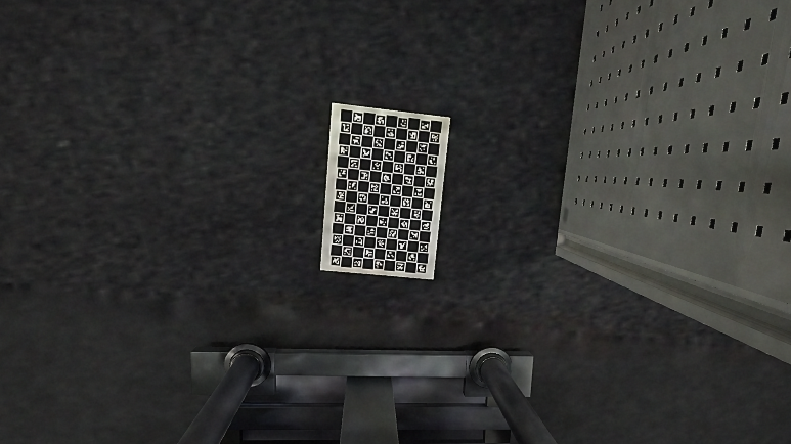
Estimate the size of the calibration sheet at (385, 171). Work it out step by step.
Physical size ≈ 29.6 cm
Edge pixels: (377, 274), (391, 110)
Size in pixels = √((391 − 377)² + (274 − 110)²) = 165 px
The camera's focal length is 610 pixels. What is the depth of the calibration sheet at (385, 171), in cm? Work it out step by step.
Distance = focal length × physical size ÷ size in pixels = 610 × 29.6 ÷ 165 = 109.4 cm
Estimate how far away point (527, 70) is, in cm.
109.2
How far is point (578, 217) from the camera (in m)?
1.008
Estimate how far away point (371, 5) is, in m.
1.041
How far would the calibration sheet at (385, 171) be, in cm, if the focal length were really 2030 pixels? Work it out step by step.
Distance = focal length × physical size ÷ size in pixels = 2030 × 29.6 ÷ 165 = 364.2 cm
